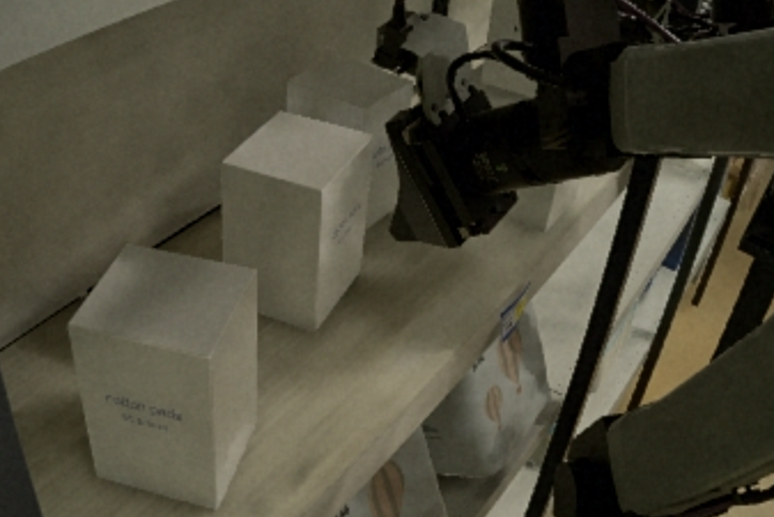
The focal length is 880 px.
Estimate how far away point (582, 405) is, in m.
1.26
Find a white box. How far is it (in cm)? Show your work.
Pixel: (288, 161)
Endpoints: (280, 319), (301, 117)
Size in pixels = sqrt((301 - 280)**2 + (319 - 117)**2) = 203 px
True size ~ 17.4 cm
Distance from the camera = focal length * true size / size in pixels = 880 * 17.4 / 203 = 75.4 cm
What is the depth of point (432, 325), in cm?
76.7
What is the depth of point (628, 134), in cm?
40.3
